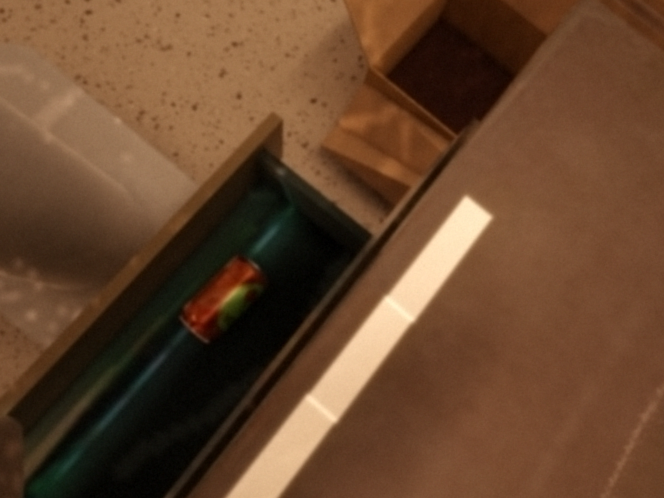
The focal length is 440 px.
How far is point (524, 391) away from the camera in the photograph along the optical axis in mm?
159

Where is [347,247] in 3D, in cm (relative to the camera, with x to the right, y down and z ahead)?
(2.5, -0.3, 68.4)

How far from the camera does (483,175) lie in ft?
0.567

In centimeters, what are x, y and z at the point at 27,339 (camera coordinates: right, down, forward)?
(-64.0, 19.0, 93.7)

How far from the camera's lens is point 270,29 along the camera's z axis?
112.8cm

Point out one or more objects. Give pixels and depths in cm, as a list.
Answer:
- orange soda can [239, 290]: 60.4 cm

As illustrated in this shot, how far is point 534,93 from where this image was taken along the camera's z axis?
0.598ft

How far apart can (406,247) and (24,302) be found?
28.47 inches

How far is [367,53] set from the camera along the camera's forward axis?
85.1cm

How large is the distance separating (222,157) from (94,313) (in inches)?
23.80

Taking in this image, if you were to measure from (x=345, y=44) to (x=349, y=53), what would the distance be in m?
0.028

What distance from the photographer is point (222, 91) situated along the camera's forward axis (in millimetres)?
1083

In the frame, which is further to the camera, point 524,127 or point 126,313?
point 126,313

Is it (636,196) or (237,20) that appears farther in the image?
(237,20)

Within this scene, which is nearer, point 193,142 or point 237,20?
point 193,142

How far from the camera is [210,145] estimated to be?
3.462ft

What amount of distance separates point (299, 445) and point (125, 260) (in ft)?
1.916

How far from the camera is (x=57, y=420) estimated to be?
610 millimetres
